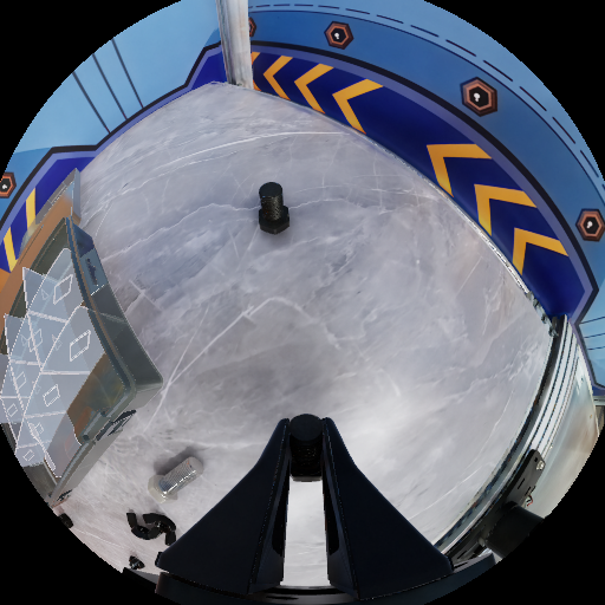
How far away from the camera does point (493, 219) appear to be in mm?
218

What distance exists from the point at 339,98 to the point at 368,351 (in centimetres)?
35.7

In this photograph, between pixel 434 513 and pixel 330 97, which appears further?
pixel 330 97

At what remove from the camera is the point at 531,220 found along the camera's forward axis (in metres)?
0.17

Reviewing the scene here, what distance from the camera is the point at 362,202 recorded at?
0.598ft

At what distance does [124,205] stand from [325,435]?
10.90 inches

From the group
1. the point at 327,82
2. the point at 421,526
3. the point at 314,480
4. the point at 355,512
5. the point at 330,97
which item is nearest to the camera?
the point at 355,512

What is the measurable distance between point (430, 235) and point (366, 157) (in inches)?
4.23

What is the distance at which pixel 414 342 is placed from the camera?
155 millimetres

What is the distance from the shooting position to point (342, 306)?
15.9 centimetres

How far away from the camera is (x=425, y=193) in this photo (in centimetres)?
19.2

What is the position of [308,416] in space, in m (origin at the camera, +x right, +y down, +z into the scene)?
(0.003, 0.049, 0.088)

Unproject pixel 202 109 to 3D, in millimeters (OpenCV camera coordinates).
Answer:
(-149, -288, 223)

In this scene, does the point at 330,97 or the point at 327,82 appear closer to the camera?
the point at 327,82

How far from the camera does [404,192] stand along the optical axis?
190 mm

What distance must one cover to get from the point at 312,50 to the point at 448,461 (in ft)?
1.71

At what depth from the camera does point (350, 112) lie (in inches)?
9.97
